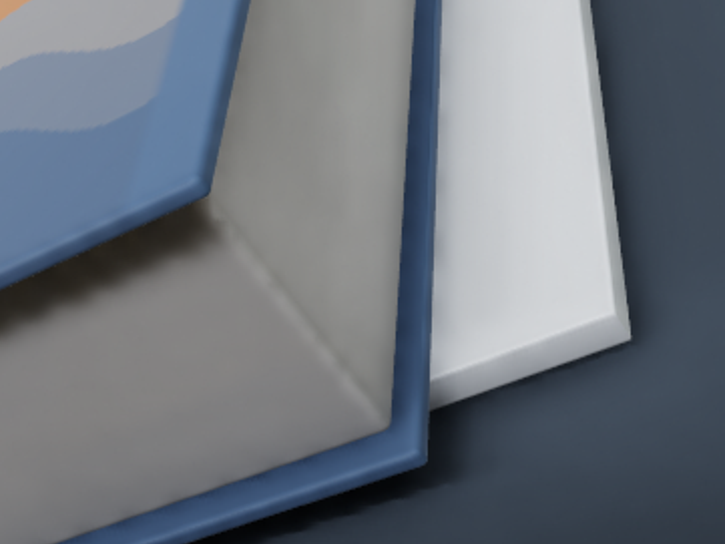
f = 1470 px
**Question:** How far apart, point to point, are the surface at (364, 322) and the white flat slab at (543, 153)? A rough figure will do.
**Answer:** 4 centimeters.

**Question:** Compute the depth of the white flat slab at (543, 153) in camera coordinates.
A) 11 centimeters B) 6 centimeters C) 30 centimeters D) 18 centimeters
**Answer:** D

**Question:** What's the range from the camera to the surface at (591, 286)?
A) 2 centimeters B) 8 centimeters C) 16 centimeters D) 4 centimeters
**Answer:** C

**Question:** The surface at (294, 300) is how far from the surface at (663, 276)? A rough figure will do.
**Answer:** 4 centimeters.

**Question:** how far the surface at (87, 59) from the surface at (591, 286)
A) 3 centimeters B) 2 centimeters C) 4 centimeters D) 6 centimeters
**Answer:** D

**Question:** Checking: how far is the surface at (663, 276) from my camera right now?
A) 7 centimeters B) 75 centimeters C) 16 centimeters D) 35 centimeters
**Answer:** C

